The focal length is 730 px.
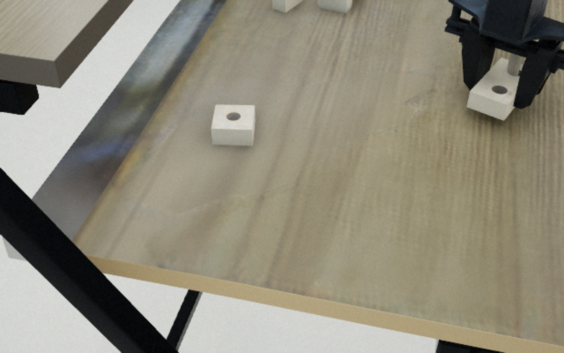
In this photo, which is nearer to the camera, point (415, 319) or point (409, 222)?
point (415, 319)

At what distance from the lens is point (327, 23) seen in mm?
659

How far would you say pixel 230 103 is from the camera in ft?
1.84

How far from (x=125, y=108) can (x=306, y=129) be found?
5.57 inches

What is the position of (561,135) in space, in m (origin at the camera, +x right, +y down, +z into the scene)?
(0.205, -0.030, 0.532)

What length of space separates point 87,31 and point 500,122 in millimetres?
315

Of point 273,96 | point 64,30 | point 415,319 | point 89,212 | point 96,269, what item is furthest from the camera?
point 273,96

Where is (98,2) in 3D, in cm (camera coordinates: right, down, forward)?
(-10.0, -9.5, 39.5)

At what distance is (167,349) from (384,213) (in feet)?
0.54

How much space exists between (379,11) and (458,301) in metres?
0.35

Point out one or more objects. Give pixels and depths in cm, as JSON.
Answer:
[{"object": "square white block", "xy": [231, 121], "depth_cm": 51.6}, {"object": "white rectangular block", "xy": [493, 86], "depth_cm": 53.9}]

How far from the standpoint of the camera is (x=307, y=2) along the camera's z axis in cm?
69.1

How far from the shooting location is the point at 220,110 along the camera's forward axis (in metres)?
0.53

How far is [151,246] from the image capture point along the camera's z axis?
0.44m

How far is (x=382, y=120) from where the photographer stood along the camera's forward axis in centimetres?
54.5

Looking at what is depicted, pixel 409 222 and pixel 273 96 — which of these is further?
pixel 273 96

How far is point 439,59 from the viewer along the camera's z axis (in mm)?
613

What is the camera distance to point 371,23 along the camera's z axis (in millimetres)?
660
